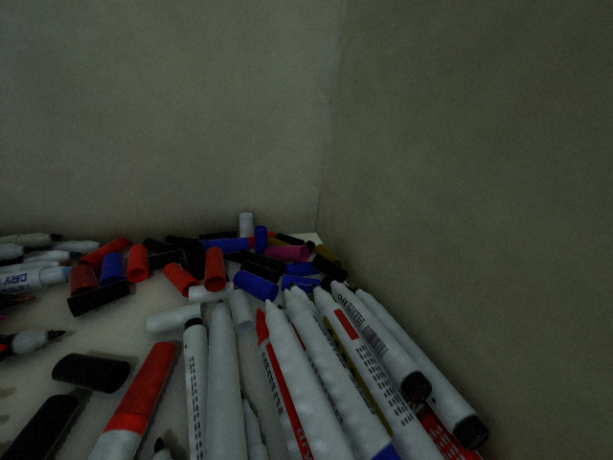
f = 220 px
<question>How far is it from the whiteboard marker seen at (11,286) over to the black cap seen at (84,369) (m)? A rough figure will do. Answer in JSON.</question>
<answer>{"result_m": 0.13}</answer>
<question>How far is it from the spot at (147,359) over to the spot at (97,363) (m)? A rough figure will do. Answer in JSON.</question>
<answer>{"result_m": 0.03}</answer>
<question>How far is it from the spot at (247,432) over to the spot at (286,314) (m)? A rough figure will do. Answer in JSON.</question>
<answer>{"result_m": 0.07}</answer>
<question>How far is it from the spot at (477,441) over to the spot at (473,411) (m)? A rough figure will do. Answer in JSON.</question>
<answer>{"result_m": 0.01}</answer>
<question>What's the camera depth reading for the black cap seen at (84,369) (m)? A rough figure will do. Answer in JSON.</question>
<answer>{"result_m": 0.13}</answer>
